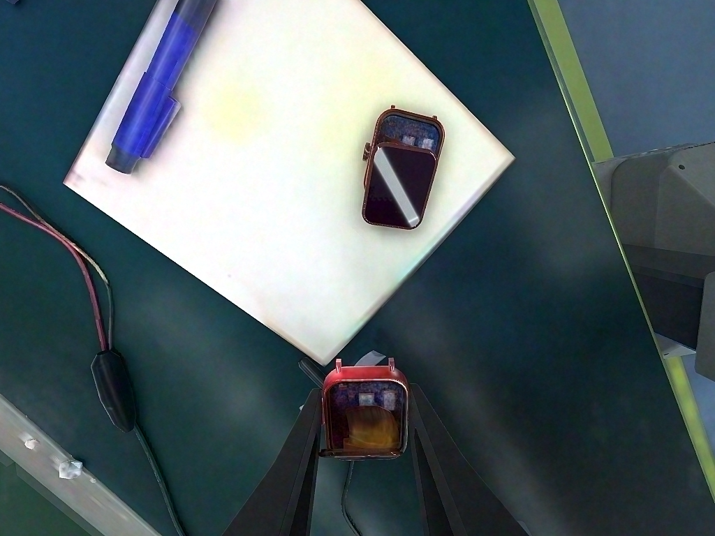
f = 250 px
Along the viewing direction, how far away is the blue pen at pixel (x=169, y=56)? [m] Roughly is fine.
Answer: 0.12 m
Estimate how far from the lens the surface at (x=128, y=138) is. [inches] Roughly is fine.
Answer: 5 in
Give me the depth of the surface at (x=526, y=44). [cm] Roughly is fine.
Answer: 13 cm
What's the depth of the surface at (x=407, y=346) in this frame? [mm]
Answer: 169 mm
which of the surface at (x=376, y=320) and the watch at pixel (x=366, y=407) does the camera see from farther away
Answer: the surface at (x=376, y=320)
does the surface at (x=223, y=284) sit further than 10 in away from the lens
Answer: nope
